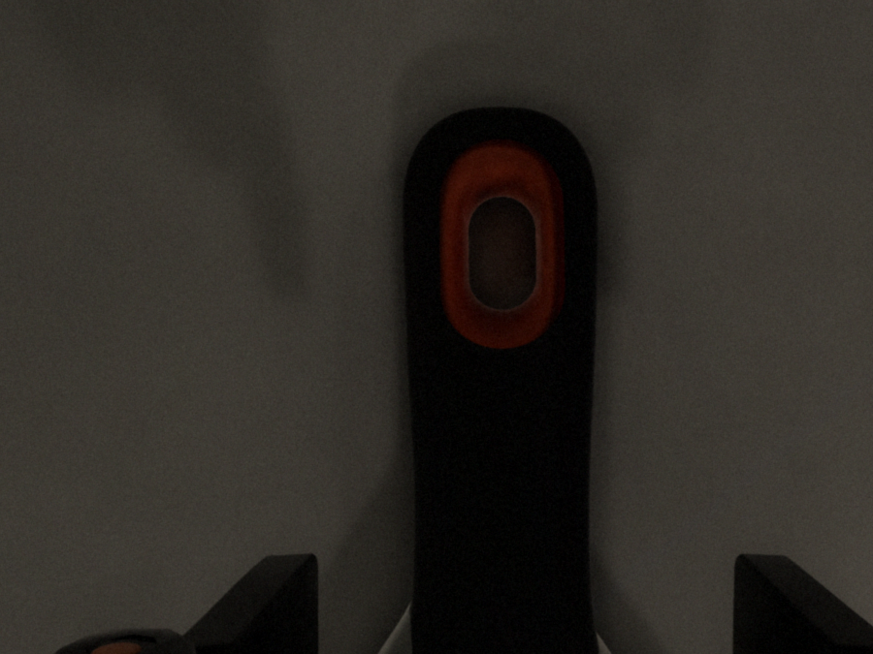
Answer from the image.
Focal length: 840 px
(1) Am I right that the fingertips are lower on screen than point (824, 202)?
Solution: yes
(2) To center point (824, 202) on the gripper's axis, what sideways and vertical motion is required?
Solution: right: 65 mm / up: 69 mm
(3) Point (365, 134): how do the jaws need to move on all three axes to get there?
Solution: left: 33 mm / up: 83 mm / forward: 59 mm
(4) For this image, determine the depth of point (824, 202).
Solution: about 180 mm
